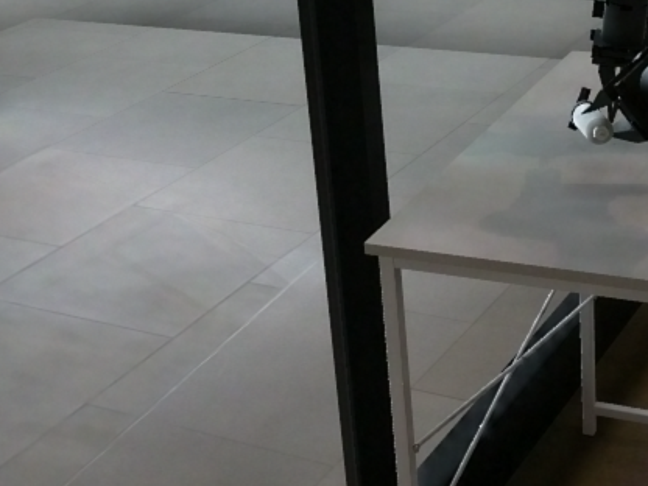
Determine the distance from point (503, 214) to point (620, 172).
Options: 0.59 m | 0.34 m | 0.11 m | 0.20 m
0.20 m
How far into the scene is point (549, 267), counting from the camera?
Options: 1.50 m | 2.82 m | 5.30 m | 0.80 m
1.50 m
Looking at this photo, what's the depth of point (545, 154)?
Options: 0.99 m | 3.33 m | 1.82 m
1.82 m
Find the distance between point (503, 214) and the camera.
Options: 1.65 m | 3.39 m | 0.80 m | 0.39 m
1.65 m
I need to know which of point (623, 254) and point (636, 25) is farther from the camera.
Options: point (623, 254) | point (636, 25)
point (636, 25)
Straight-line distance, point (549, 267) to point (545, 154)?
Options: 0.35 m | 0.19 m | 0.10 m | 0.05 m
0.35 m
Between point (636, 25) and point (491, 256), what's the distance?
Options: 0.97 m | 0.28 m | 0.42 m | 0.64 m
0.42 m
